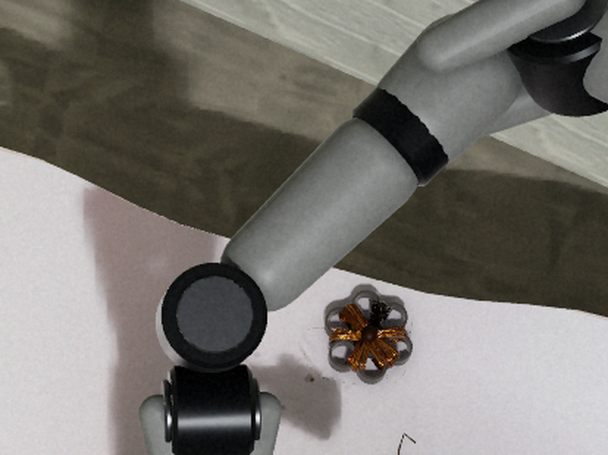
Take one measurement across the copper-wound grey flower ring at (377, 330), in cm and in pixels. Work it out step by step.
Real span ≈ 6.7 cm
Endpoints: (329, 362), (406, 312)
Apparent span = √((406 - 329)² + (362 - 312)²) = 92 px
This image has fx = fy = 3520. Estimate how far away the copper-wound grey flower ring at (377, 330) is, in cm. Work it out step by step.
Depth = focal length × real span / apparent span = 3520 × 6.7 / 92 = 256.3 cm
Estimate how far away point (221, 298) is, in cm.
209.9
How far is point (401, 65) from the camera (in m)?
2.138
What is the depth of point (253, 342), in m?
2.104
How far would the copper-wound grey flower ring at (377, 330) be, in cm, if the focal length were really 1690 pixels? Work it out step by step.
Depth = focal length × real span / apparent span = 1690 × 6.7 / 92 = 123.1 cm
